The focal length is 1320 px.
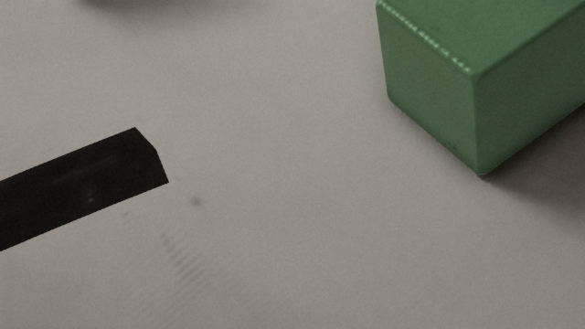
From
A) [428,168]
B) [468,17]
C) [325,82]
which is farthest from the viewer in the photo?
[325,82]

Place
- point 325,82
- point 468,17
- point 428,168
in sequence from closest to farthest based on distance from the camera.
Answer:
point 468,17 → point 428,168 → point 325,82

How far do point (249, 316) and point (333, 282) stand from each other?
27mm

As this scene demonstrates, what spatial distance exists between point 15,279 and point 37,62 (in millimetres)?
95

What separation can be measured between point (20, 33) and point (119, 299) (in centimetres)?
13.1

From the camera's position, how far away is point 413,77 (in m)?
0.41

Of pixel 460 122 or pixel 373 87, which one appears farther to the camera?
pixel 373 87

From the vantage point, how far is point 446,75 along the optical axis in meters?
0.39

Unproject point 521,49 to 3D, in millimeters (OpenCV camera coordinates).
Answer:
(67, -33, 384)

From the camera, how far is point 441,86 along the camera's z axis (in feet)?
1.31

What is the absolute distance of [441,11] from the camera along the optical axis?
0.40 m

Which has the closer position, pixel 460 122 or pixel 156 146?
pixel 460 122

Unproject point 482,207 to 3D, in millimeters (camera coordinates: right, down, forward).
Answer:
(59, 13, 408)

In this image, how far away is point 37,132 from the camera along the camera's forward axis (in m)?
0.46

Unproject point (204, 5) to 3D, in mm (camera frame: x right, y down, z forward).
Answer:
(-32, -58, 483)

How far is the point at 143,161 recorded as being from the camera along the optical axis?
440 millimetres

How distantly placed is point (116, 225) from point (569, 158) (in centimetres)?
14.6

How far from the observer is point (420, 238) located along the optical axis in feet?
1.33

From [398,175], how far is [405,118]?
0.079 feet

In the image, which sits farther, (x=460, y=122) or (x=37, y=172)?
(x=37, y=172)

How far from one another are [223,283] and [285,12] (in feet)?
0.38

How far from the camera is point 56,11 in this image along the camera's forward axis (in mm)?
493

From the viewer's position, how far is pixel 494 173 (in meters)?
0.42
